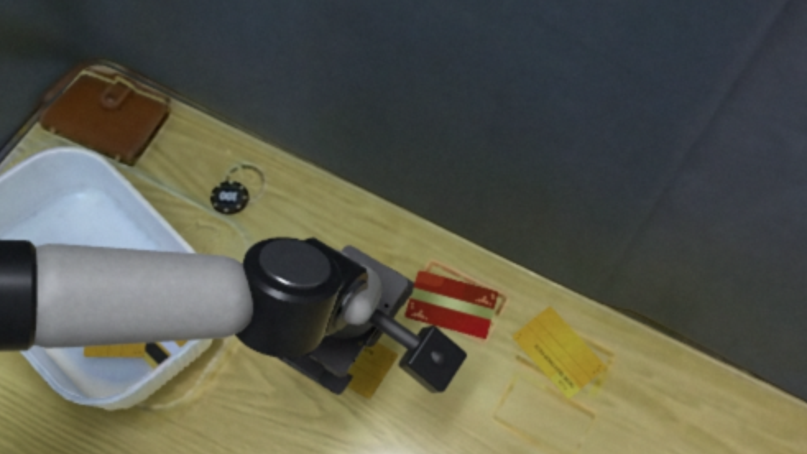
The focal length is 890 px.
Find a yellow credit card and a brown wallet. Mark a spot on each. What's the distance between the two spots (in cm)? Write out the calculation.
Yellow credit card: pixel (539, 336), depth: about 91.6 cm
Brown wallet: pixel (115, 115), depth: about 93.8 cm
Offset across the image: about 50.1 cm
Depth offset = 93.8 - 91.6 = 2.2 cm
Straight-line distance = sqrt(offset across the image^2 + depth offset^2) = sqrt(50.1^2 + 2.2^2) = 50.1 cm
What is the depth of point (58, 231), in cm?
89.1
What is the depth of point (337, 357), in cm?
73.6
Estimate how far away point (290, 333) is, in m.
0.576
